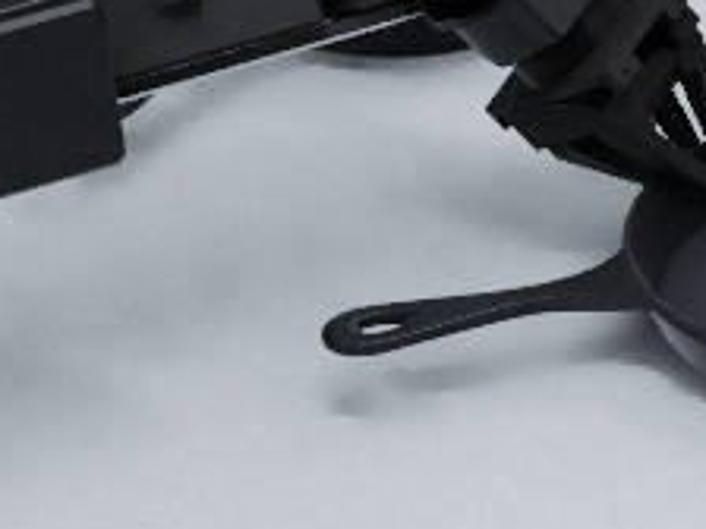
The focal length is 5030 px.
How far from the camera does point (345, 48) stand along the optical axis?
2.459 metres

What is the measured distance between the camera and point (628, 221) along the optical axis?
2.242 m

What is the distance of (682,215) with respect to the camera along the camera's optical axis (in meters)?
2.282

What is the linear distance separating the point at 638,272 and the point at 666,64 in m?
0.102

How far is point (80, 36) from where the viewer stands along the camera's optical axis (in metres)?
2.110

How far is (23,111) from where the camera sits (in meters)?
2.115

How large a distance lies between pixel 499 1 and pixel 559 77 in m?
0.048

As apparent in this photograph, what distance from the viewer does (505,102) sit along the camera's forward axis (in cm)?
228.0

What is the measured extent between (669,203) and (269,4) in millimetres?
224

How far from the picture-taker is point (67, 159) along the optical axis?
2.133 metres

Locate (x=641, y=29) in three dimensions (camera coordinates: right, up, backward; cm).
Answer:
(12.7, 10.4, -222.2)

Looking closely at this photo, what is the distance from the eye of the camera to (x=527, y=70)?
225.0cm

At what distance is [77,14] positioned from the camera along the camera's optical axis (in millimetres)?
2105

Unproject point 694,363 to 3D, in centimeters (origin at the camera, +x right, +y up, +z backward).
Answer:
(14.9, -4.3, -219.5)

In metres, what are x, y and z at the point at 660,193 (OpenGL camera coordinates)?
(0.139, 0.032, -2.272)

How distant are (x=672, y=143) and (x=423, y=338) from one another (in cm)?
16.2
